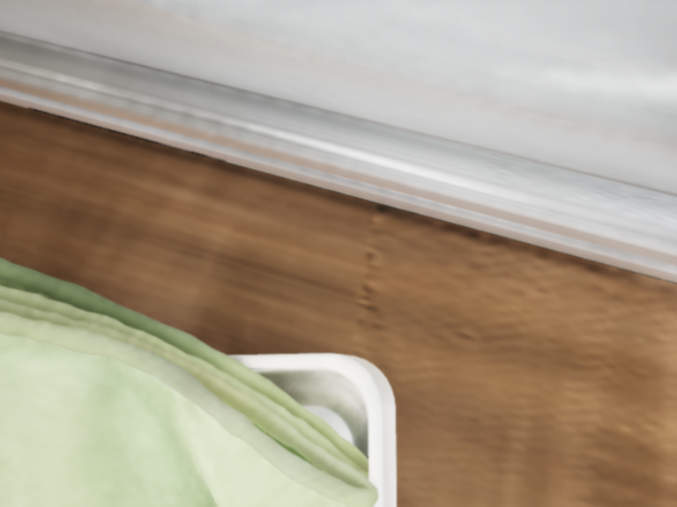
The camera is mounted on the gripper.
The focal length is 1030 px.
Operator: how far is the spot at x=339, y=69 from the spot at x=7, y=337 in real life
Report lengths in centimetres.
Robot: 5.3 cm.
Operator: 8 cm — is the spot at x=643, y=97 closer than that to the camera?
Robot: No.
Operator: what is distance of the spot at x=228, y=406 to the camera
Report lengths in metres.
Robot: 0.128 m.
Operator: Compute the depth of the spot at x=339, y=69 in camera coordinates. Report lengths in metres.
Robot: 0.133 m.
